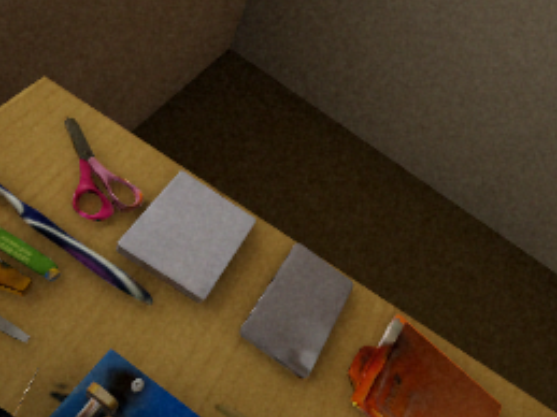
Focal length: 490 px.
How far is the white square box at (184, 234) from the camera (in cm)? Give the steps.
True size ≈ 9.8 cm
Opposite edges: (157, 276), (214, 191)
Size in pixels = √((214 − 157)² + (276 − 191)²) = 102 px
Depth = focal length × true size / size in pixels = 490 × 9.8 / 102 = 47.1 cm
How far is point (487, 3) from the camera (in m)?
1.215
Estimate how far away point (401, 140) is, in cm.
164.4
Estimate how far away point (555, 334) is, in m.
1.631
